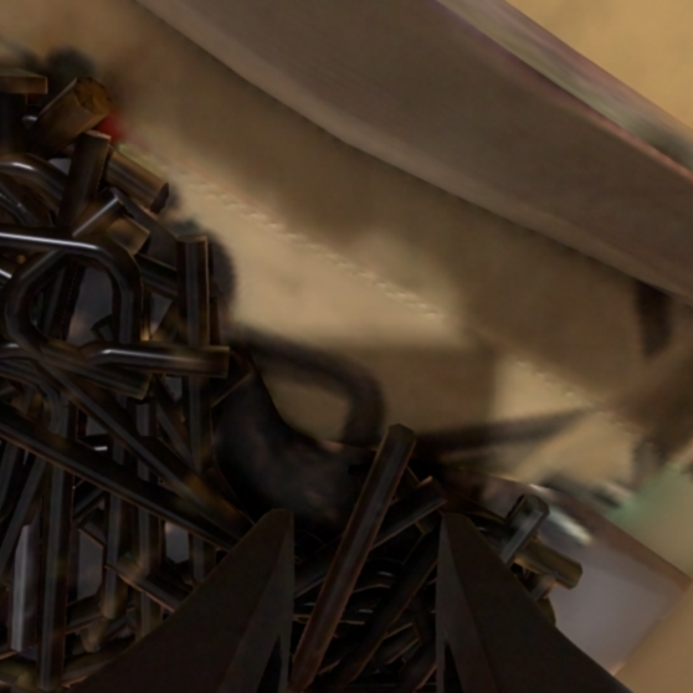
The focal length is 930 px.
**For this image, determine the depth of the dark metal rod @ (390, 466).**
12.8 cm

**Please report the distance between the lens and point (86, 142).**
12.0 cm

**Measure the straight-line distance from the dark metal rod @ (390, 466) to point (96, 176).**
5.5 cm

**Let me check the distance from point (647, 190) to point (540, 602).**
9.4 cm

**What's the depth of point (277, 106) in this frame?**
12.3 cm

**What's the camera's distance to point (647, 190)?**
6.7 cm

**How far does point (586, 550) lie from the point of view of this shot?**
14.7 cm

